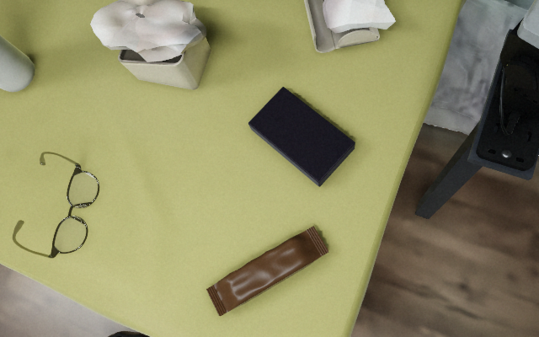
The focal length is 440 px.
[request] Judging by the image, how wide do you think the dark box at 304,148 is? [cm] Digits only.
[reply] 8.0
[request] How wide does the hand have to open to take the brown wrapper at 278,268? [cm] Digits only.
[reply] 4.3
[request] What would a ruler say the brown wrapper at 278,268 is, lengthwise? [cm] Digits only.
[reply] 17.1
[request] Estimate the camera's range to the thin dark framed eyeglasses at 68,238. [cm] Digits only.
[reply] 66.4
